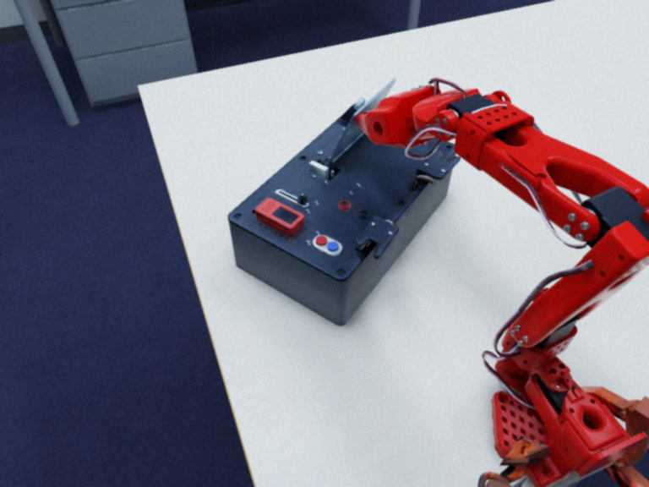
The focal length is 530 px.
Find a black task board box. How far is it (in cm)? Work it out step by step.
Location: (382, 194)
Opposite edges: (298, 153), (396, 261)
Apparent size = √((396 - 298)² + (261 - 153)²) = 146 px
Real size ≈ 17.3 cm
Depth = focal length · real size / apparent size = 530 · 17.3 / 146 = 62.8 cm
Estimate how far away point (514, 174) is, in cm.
36.6
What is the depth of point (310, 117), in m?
0.820
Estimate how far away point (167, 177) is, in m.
0.729
